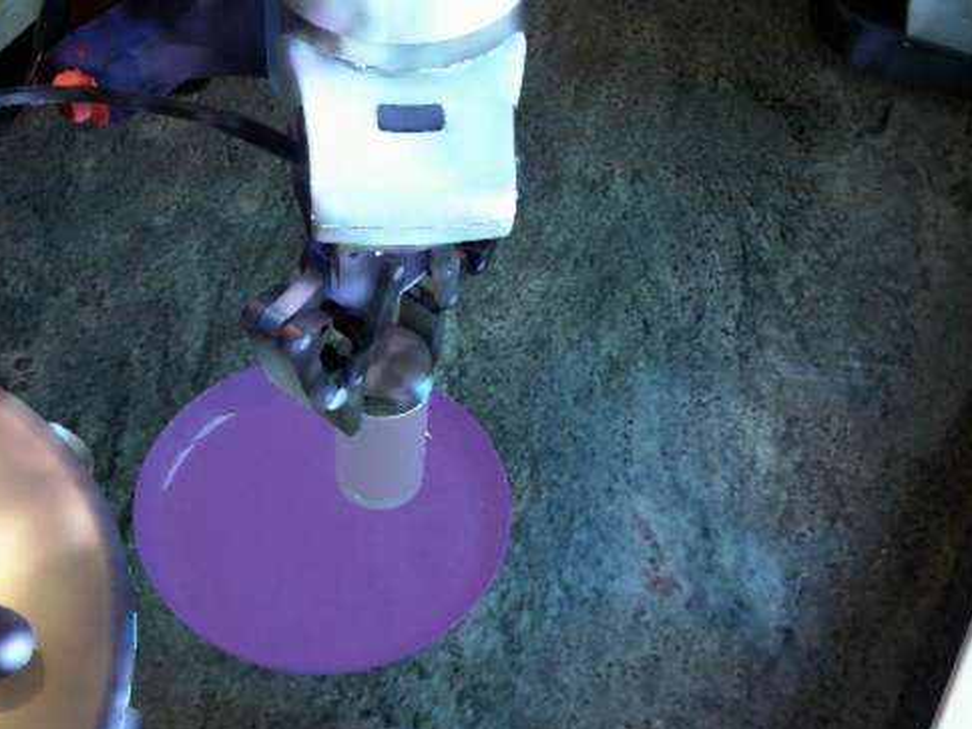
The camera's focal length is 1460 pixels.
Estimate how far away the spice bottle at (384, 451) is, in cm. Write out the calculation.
Actual span ~ 4.2 cm
Edge pixels: (335, 451), (425, 451)
Apparent span = 425 - 335 = 90 px
Distance from the camera = focal length * actual span / apparent span = 1460 * 4.2 / 90 = 68.1 cm
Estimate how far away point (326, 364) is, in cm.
60.0
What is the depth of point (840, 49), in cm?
96.9
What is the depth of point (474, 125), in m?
0.450
